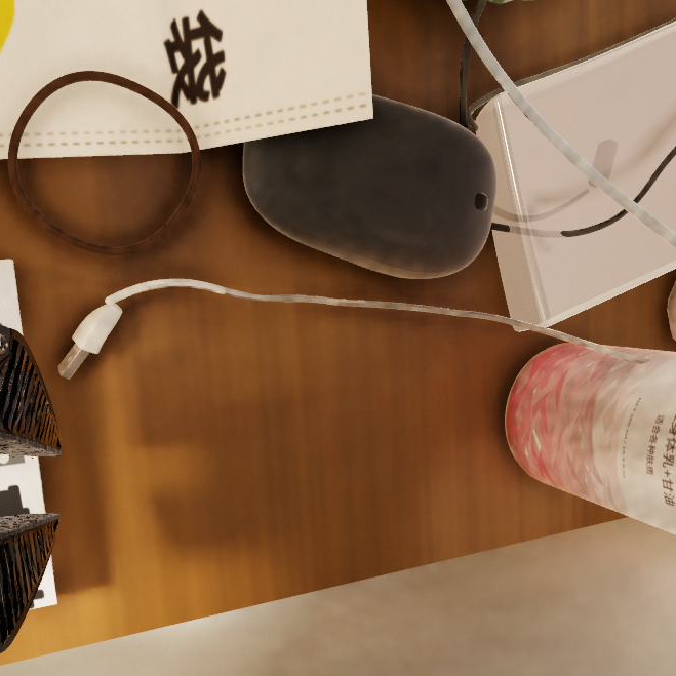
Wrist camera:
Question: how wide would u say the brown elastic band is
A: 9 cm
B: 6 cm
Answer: B

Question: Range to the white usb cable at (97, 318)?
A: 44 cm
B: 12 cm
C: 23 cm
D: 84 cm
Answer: C

